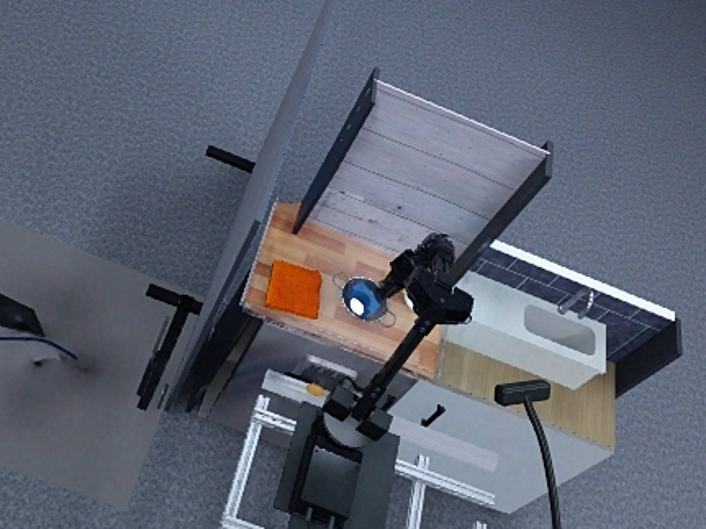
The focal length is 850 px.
Going straight from the orange cloth at pixel 287,293 to the silver metal bowl at pixel 356,308 covers 0.13 m.
The Euclidean distance from pixel 89,213 to pixel 561,441 measures 1.32 m.
The direct distance between pixel 202,488 and pixel 156,58 works out to 1.37 m.
How much farther pixel 202,488 is than the orange cloth at pixel 287,293 from the camera: 0.37 m.
Judging by eye, the silver metal bowl at pixel 356,308 is 1.64 m from the camera.
